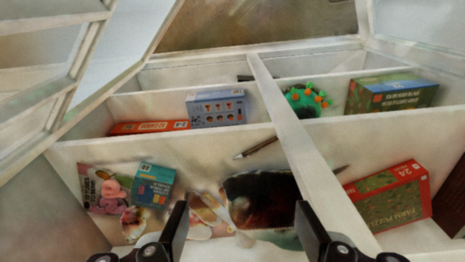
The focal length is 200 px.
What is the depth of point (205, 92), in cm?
69.1
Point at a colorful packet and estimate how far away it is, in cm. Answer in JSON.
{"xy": [98, 194], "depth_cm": 53.0}
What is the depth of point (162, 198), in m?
0.484
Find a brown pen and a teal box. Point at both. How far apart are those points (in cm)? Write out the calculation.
Brown pen: pixel (270, 141), depth ≈ 45.1 cm
Teal box: pixel (158, 182), depth ≈ 45.7 cm
Offset across the image ≈ 26.7 cm
Depth offset = 45.7 − 45.1 = 0.6 cm
Distance = √(offset across the image² + depth offset²) = √(26.7² + 0.6²) = 26.7 cm
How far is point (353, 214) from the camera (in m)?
0.226
